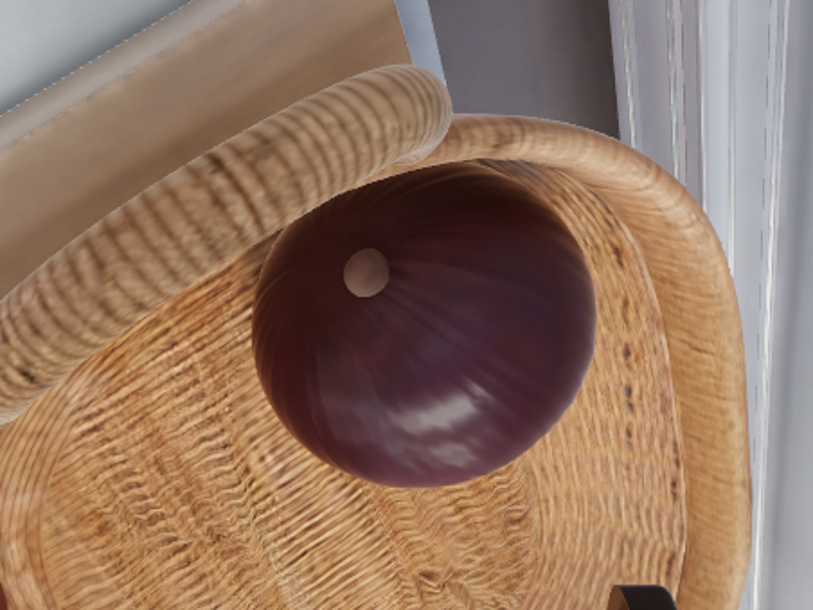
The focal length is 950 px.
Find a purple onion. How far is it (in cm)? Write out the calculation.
Location: (436, 355)
Opposite edges: (261, 384), (589, 275)
Size in the image = √((589 - 261)² + (384 - 275)²) = 346 px
True size ≈ 8.4 cm
Depth = focal length × true size / size in the image = 950 × 8.4 / 346 = 23.1 cm
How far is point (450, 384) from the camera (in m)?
0.215
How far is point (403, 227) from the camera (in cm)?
22.0
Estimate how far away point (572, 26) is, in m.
0.586
